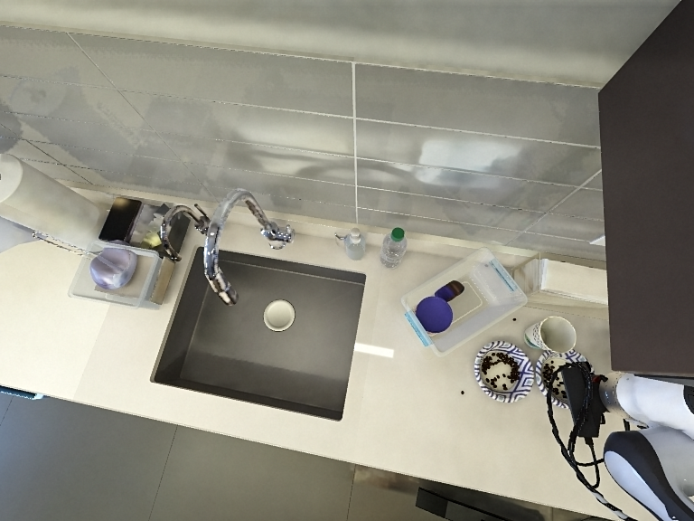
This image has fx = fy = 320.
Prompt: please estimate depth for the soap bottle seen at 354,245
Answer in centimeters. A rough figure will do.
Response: 87 cm.

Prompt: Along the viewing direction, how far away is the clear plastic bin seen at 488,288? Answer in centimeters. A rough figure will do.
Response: Somewhere near 89 cm.

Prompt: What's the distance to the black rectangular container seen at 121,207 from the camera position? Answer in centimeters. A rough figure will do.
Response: Approximately 95 cm.

